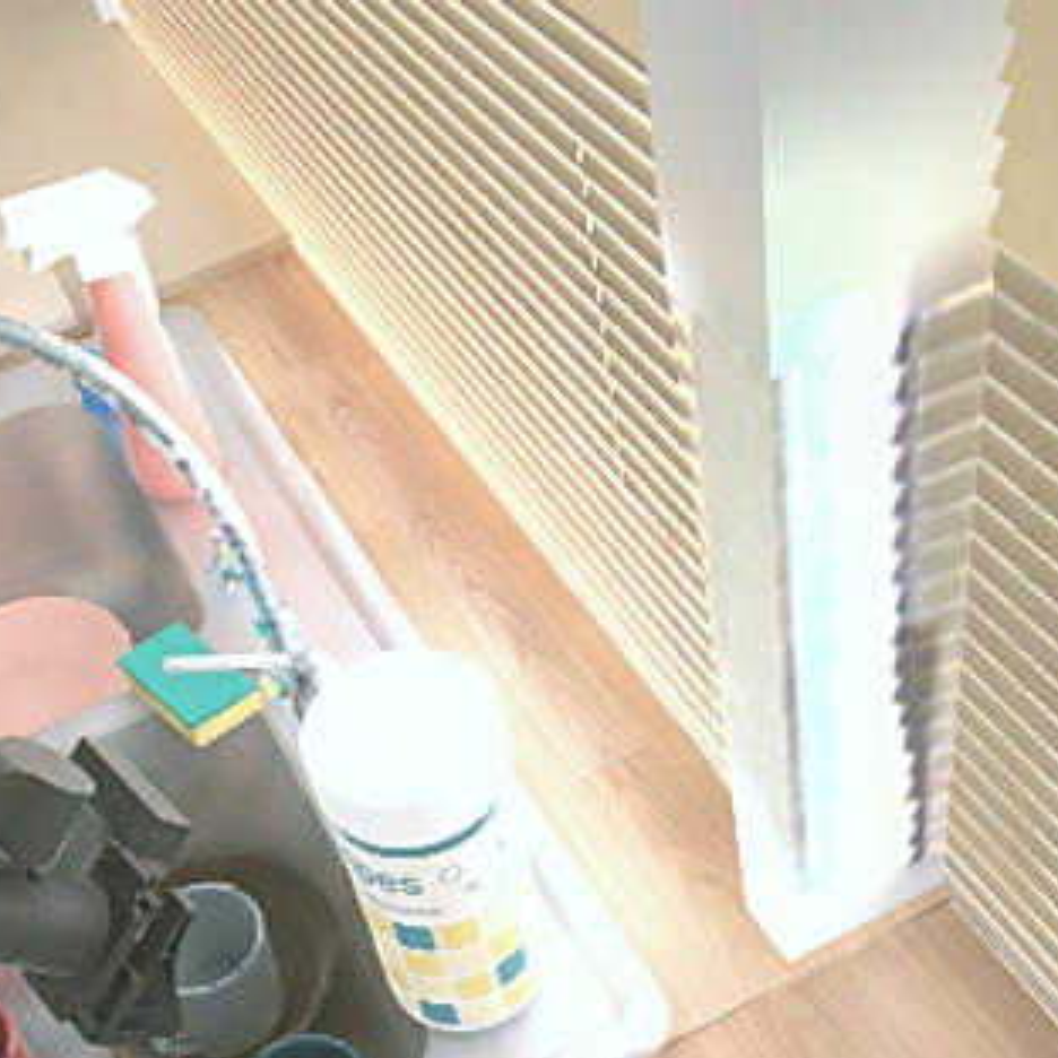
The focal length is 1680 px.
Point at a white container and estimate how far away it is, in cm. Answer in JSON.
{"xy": [435, 757], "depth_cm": 79.0}
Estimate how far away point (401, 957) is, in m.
0.892
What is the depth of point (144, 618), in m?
1.486
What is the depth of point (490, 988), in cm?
90.7
